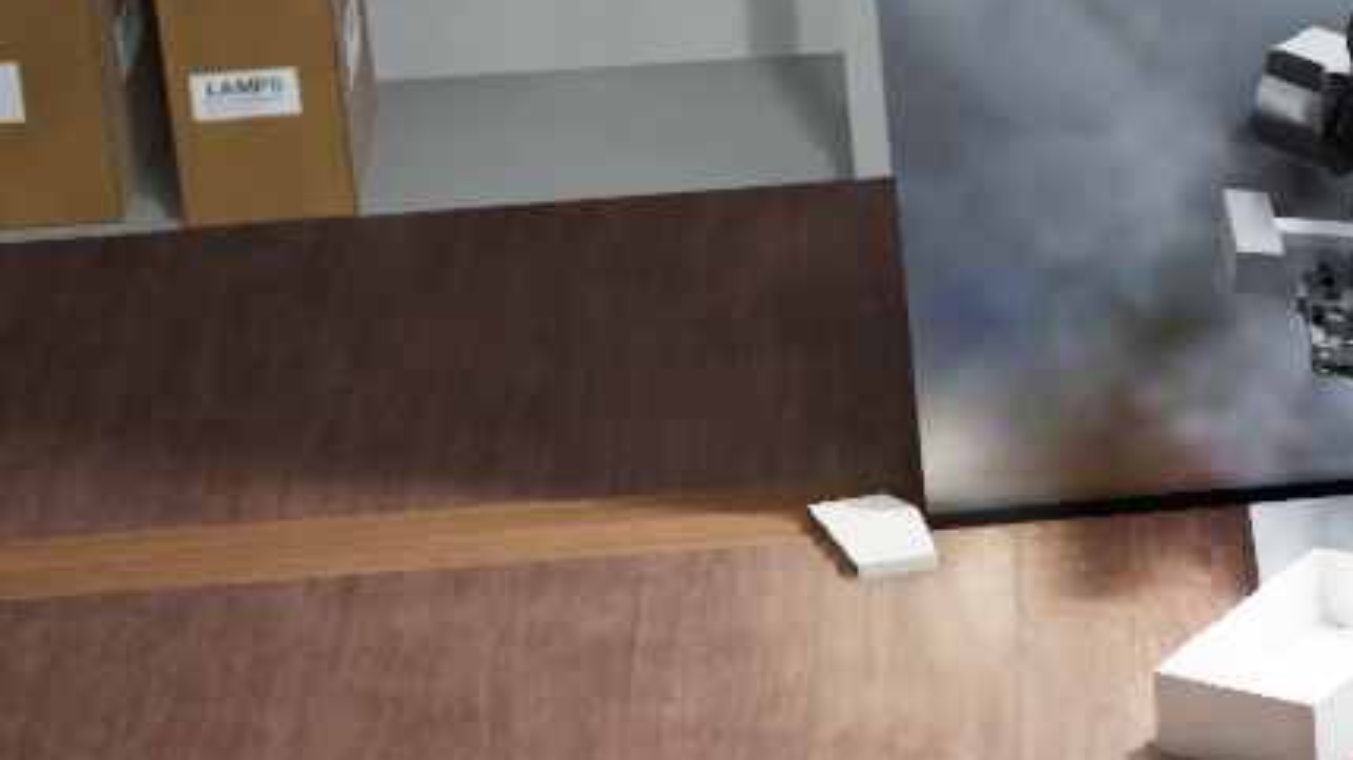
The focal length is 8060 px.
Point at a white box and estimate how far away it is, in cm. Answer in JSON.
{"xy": [1247, 676], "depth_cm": 437.0}
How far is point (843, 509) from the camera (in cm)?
460.1
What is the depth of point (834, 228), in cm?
500.4
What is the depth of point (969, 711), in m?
4.376
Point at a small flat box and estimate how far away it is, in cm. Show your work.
Location: (865, 550)
Opposite edges: (830, 543), (926, 528)
Size in pixels = √((926 − 830)² + (543 − 528)²) = 97 px
True size ≈ 5.5 cm
Distance = focal length × true size / size in pixels = 8060 × 5.5 / 97 = 457.0 cm
